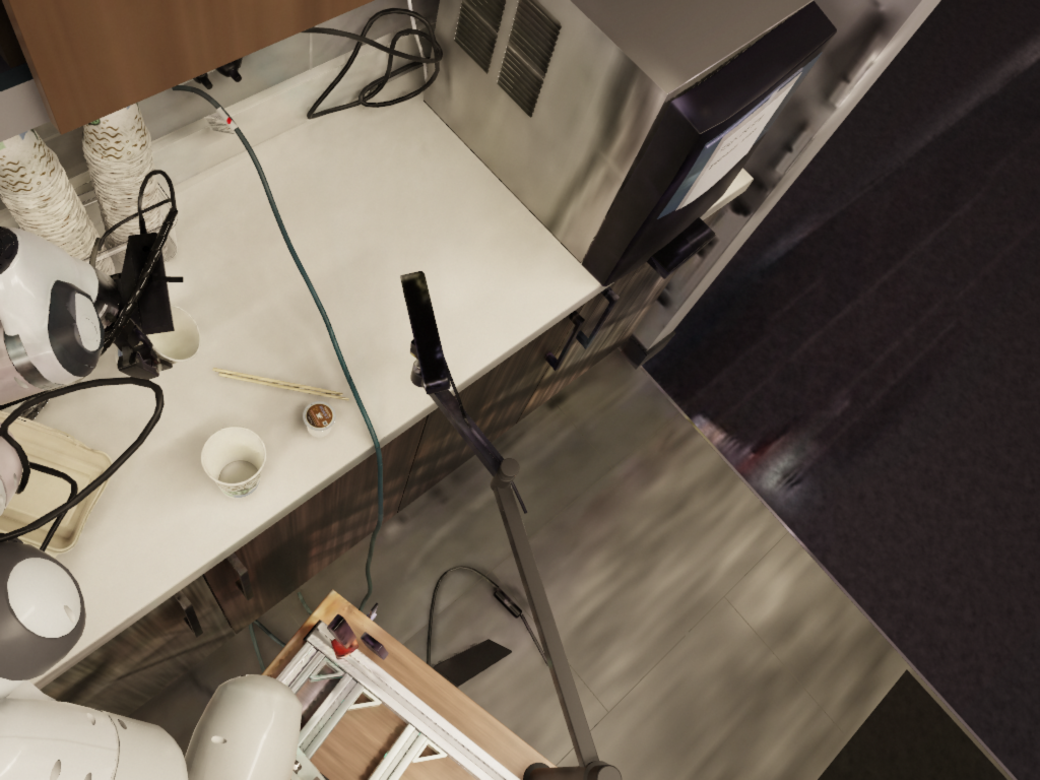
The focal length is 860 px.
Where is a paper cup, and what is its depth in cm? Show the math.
Pixel: (247, 451)
Edges: (211, 434), (258, 482)
Size in pixels = sqrt((258 - 211)^2 + (482 - 434)^2) = 67 px
Actual size ≈ 10.2 cm
Depth = focal length * actual size / size in pixels = 860 * 10.2 / 67 = 130.9 cm
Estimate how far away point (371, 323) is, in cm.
147.4
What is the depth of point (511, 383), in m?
1.846
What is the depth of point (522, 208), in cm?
164.2
